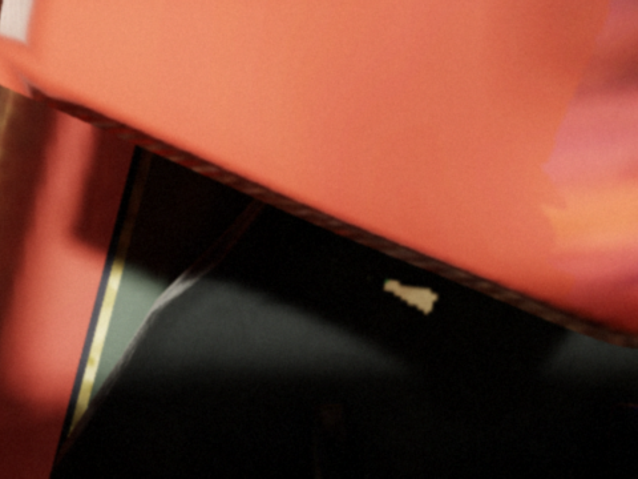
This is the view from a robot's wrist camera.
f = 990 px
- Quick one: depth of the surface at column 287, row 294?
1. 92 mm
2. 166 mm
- 2
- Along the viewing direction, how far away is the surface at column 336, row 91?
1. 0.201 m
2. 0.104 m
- 2
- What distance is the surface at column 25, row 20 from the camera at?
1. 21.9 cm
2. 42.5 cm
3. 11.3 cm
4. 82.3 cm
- 3
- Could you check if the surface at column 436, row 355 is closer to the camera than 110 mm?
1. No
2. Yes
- 1
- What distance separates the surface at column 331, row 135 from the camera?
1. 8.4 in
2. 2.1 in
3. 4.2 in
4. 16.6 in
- 3
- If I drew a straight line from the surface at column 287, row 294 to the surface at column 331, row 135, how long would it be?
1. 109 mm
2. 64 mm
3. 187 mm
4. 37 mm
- 2
